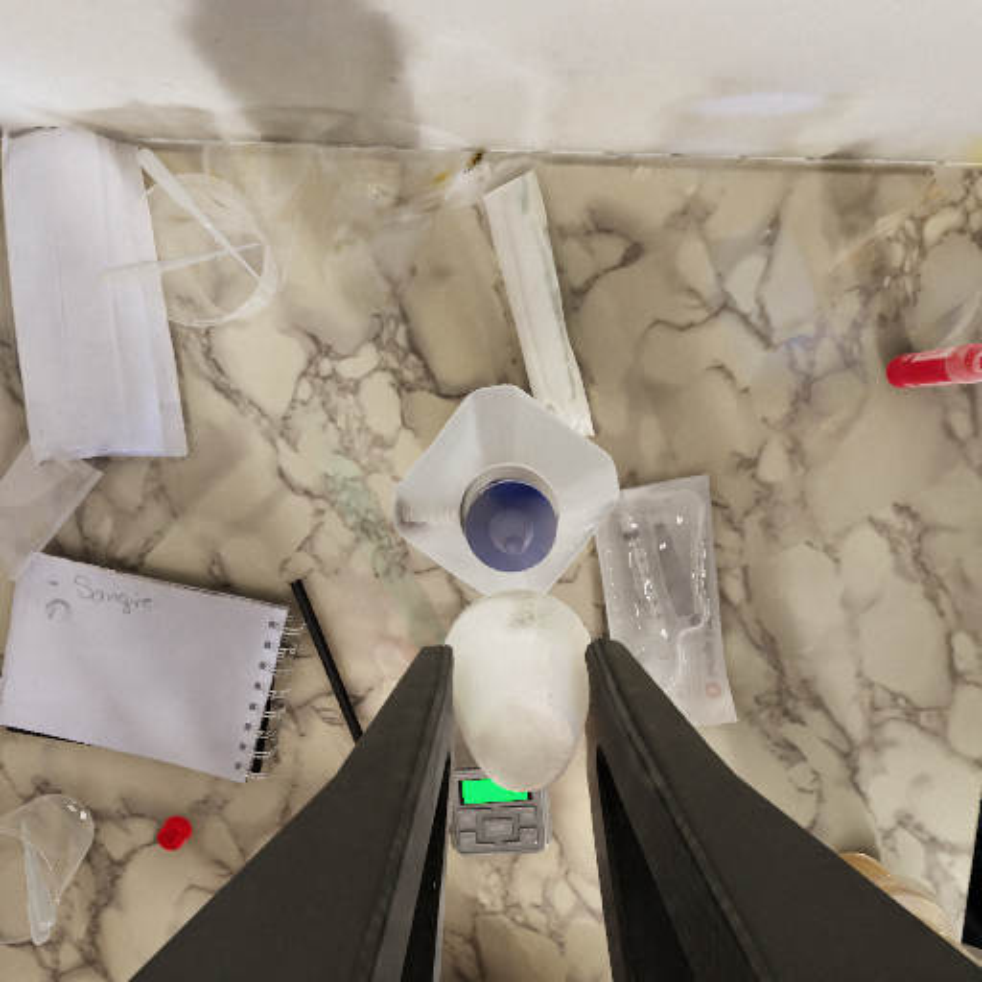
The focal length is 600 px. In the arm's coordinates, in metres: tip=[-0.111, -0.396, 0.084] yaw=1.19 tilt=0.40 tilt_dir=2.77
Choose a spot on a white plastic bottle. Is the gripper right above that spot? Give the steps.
White plastic bottle: pixel (505, 445)
Where the gripper would land: (508, 558)
Offset right in the picture ≈ -0.001 m
Offset up in the picture ≈ 0.032 m
Picture right, in the arm's axes = (cos(yaw), sin(yaw)) = (cos(1.19), sin(1.19)) = (0.372, 0.928)
Picture up, in the arm's axes = (-sin(yaw), cos(yaw)) = (-0.928, 0.372)
Move = offset right × picture right + offset up × picture up = -0.001 × (0.372, 0.928) + 0.032 × (-0.928, 0.372) = (-0.030, 0.011) m
New position = tip + move = (-0.111, -0.396) + (-0.030, 0.011) = (-0.141, -0.385) m
Length of the move = √((-0.030)² + 0.011²) = 0.032 m
Lined up (within 0.02 m)? 0.032 ≥ 0.02, so no
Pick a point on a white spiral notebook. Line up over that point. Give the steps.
White spiral notebook: pixel (87, 670)
Where the gripper would land: (508, 558)
Offset right in the picture ≈ -0.241 m
Offset up in the picture ≈ -0.104 m
Picture right, in the arm's axes = (cos(yaw), sin(yaw)) = (cos(1.19), sin(1.19)) = (0.372, 0.928)
Picture up, in the arm's axes = (-sin(yaw), cos(yaw)) = (-0.928, 0.372)
Move = offset right × picture right + offset up × picture up = -0.241 × (0.372, 0.928) + (-0.104) × (-0.928, 0.372) = (0.007, -0.262) m
New position = tip + move = (-0.111, -0.396) + (0.007, -0.262) = (-0.104, -0.658) m
Length of the move = √(0.007² + (-0.262)²) = 0.262 m
Lined up before the move (within 0.02 m)? 0.262 ≥ 0.02, so no
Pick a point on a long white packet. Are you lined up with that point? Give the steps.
Long white packet: pixel (534, 275)
Where the gripper would land: (508, 558)
Offset right in the picture ≈ 0.018 m
Offset up in the picture ≈ 0.117 m
Picture right, in the arm's axes = (cos(yaw), sin(yaw)) = (cos(1.19), sin(1.19)) = (0.372, 0.928)
Picture up, in the arm's axes = (-sin(yaw), cos(yaw)) = (-0.928, 0.372)
Move = offset right × picture right + offset up × picture up = 0.018 × (0.372, 0.928) + 0.117 × (-0.928, 0.372) = (-0.102, 0.060) m
New position = tip + move = (-0.111, -0.396) + (-0.102, 0.060) = (-0.213, -0.336) m
Length of the move = √((-0.102)² + 0.060²) = 0.118 m
Lined up (within 0.02 m)? 0.118 ≥ 0.02, so no
